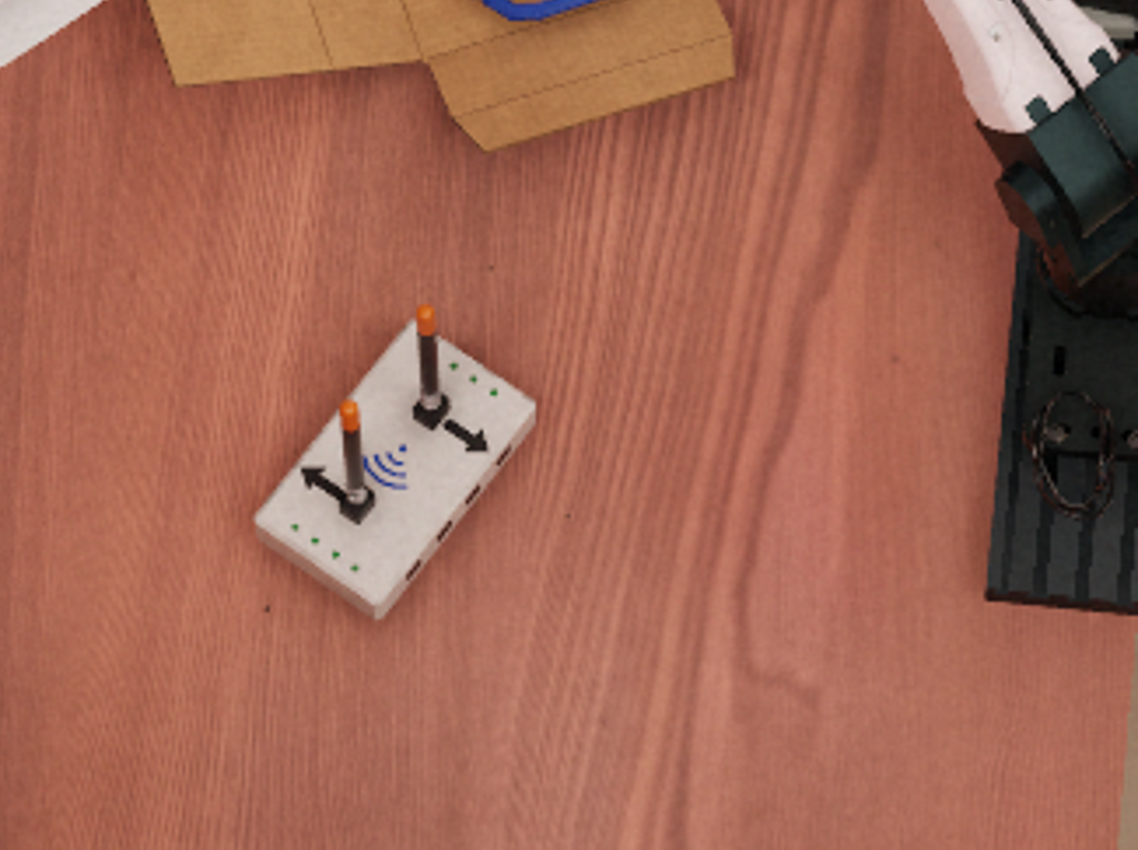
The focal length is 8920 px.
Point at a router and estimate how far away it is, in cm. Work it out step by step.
Location: (435, 397)
Endpoints: (311, 574), (477, 364)
Apparent size = √((477 - 311)² + (574 - 364)²) = 268 px
True size ≈ 13.2 cm
Depth = focal length × true size / apparent size = 8920 × 13.2 / 268 = 439.3 cm
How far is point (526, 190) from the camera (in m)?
4.381
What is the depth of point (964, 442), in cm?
431.2
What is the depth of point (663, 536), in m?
4.302
